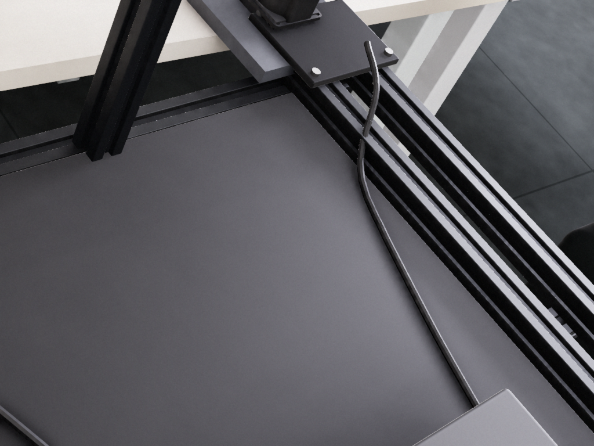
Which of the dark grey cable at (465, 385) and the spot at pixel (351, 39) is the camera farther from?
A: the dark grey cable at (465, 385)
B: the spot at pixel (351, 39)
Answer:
B
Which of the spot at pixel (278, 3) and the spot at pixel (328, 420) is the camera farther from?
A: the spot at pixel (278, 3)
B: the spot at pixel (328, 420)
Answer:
A
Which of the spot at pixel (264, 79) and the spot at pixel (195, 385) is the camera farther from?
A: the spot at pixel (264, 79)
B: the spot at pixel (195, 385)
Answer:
A
